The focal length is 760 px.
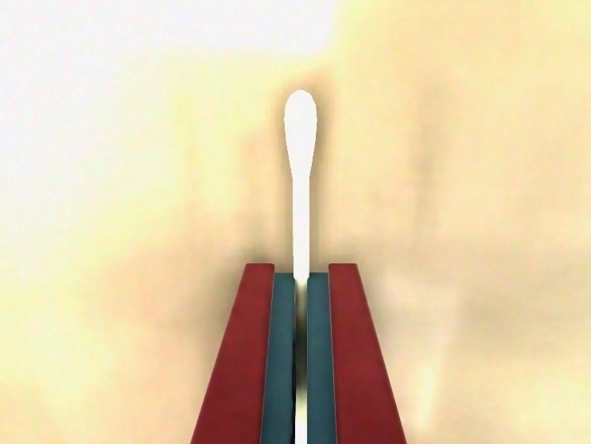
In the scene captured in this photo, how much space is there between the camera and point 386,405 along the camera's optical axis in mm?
82

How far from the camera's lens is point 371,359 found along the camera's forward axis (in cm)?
8.9

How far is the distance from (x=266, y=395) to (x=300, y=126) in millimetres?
34

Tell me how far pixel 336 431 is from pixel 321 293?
28 mm

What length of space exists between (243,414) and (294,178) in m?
0.03

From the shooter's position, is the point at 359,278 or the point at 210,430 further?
the point at 359,278

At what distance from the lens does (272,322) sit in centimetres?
9.8

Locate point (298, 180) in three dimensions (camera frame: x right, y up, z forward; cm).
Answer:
(0.0, 0.6, 10.1)

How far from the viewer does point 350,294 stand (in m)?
0.10

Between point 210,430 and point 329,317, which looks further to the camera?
point 329,317

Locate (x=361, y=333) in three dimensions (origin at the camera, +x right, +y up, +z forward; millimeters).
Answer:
(8, -14, 94)

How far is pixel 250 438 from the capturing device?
0.08 metres

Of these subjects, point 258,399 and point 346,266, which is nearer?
point 258,399

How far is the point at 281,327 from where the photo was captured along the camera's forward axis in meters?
0.10

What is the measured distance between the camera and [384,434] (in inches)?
3.06

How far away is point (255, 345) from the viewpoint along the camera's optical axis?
0.09 m

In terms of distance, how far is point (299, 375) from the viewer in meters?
0.12

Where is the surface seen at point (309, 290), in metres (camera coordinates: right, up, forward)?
(0.002, -0.009, 0.105)
